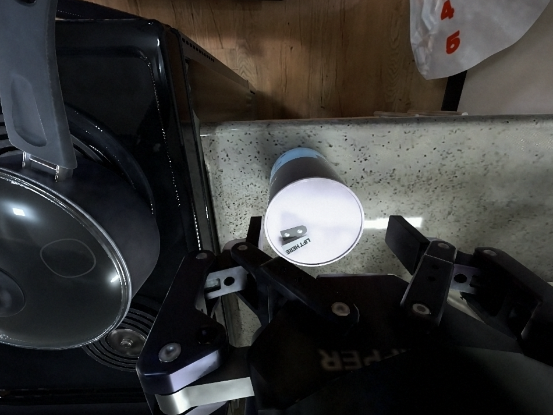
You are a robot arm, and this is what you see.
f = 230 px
### Let me know how far beyond the blue salt canister located at <304, 229> the spot at <322, 29> sits along the viewing direction. Report lengths in m. Number only.
0.766

### Let me know how far beyond the spot at <476, 272> the grey pot located at <54, 159> sits along the viewing direction. Report lengths in m. Number only.
0.076

### Let me know how far beyond the spot at <465, 323> the spot at <280, 86> sits along the viewing direction. Report lengths in m. Number only.
0.982

### Let me know how far beyond the spot at <552, 52> the spot at <298, 46> sits along the viewing direction. Report lengths in m. Number only.
0.368

### Estimate the distance from the camera to the spot at <170, 99>. Report lengths in m. Number only.
0.240

### How much distance lies between the grey pot located at <54, 159> and the blue salt canister located at <304, 229>, point to point in m? Number only.
0.199

